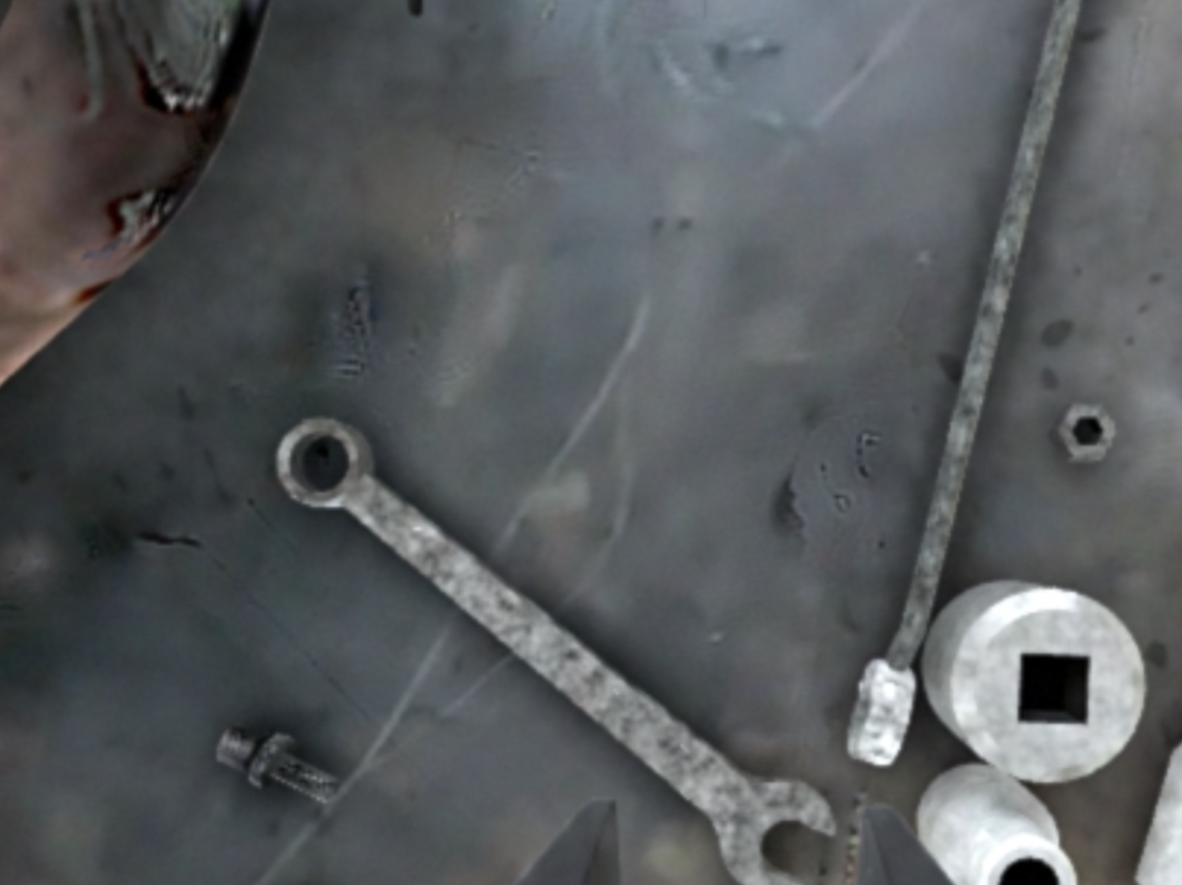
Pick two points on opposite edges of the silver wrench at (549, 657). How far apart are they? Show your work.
Physical span ≈ 13.3 cm
Edges: (279, 444), (767, 829)
Span in pixels = √((767 - 279)² + (829 - 444)²) = 622 px
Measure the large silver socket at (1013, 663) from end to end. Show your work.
Physical span ≈ 4.5 cm
Edges: (938, 613), (1129, 739)
Span in pixels = √((1129 - 938)² + (739 - 613)²) = 229 px
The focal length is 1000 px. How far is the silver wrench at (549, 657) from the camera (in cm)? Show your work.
Distance from the camera = focal length · physical span / span in pixels = 1000 · 13.3 / 622 = 21.4 cm
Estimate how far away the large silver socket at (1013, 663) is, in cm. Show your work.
Distance from the camera = focal length · physical span / span in pixels = 1000 · 4.5 / 229 = 19.7 cm
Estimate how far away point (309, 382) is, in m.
0.22
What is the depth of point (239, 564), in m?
0.22
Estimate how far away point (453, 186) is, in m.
0.22
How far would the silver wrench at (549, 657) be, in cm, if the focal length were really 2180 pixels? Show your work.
Distance from the camera = focal length · physical span / span in pixels = 2180 · 13.3 / 622 = 46.6 cm
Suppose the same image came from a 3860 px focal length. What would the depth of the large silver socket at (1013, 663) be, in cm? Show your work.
Distance from the camera = focal length · physical span / span in pixels = 3860 · 4.5 / 229 = 75.9 cm
